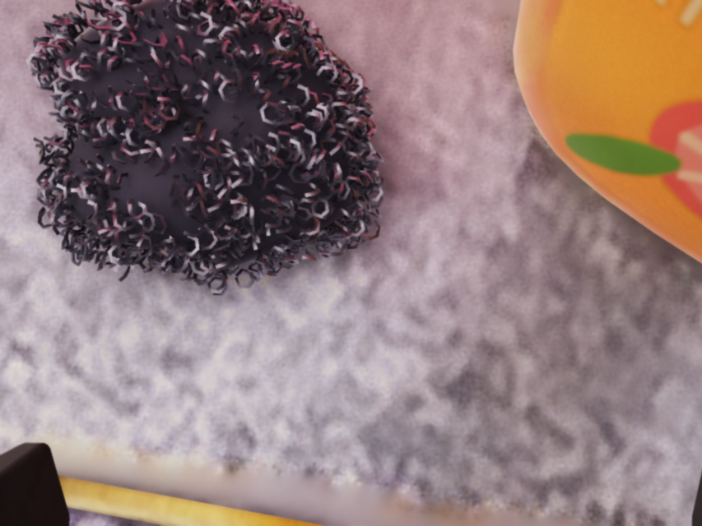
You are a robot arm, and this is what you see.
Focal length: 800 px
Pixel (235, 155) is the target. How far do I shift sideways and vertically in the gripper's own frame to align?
left 29 mm, up 19 mm
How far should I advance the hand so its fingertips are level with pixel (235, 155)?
64 mm
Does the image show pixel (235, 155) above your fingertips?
yes
